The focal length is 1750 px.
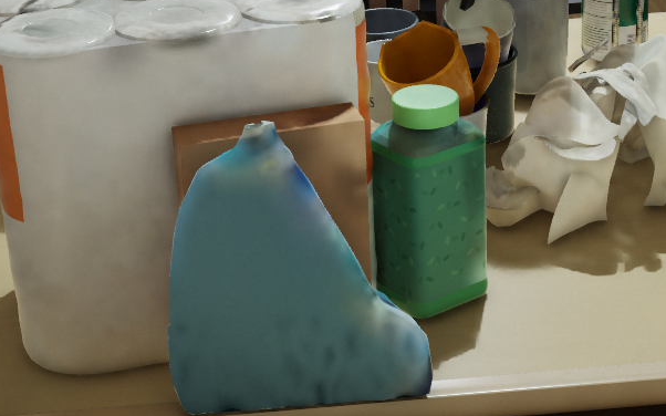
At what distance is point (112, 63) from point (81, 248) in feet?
0.53

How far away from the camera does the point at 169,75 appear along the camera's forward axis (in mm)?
1391

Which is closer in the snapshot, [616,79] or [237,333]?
[237,333]

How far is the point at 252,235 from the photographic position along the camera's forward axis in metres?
1.35

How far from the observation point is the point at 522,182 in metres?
1.71

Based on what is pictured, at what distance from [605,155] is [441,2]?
0.74 meters

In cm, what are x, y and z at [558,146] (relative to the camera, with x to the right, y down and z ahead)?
(21.3, -5.8, 165.3)

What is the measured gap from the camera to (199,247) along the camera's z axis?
1.35m

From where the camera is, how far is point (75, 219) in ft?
4.67

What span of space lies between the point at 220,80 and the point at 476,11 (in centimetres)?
55.2

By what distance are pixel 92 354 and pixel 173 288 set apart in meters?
0.15

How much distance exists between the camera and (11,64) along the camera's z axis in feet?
4.50

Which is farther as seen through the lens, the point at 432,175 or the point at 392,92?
the point at 392,92

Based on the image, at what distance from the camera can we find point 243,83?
55.47 inches

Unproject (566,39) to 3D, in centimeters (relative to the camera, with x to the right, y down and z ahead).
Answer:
(26.8, -19.3, 200.0)

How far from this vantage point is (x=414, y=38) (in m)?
1.77

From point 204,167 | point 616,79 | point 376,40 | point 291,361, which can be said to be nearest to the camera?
point 204,167
